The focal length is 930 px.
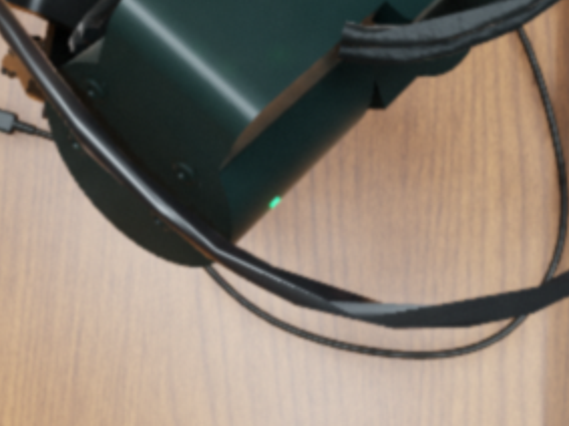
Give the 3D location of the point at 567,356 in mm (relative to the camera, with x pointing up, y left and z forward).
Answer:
(-70, -137, 457)

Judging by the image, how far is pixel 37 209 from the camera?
0.47m

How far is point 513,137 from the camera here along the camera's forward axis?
465mm

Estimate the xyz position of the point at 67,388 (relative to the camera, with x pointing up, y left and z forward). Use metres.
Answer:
(-0.088, 0.109, 0.461)

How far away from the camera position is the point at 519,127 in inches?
18.33

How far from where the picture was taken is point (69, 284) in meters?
0.47

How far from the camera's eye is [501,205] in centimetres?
46.3

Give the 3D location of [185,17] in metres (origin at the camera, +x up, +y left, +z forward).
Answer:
(0.039, 0.019, 0.182)

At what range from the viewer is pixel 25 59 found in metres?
0.19

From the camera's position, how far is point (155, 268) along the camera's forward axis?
0.47m

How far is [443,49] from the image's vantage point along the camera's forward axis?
195 mm

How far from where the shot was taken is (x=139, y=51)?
0.18 m
